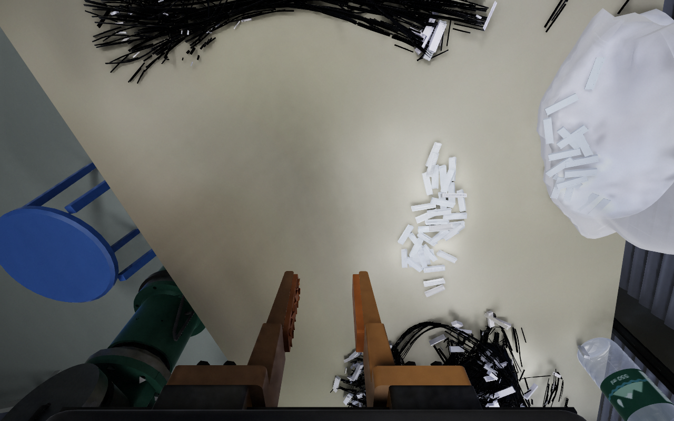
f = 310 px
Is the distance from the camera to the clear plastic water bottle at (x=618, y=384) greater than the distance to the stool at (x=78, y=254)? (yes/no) No.
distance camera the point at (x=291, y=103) It's roughly 35 cm from the lens.
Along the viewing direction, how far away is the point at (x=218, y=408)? Approximately 8 cm.
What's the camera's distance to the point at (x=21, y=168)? 116 cm or so.
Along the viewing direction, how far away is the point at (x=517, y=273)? Roughly 46 cm from the viewpoint.
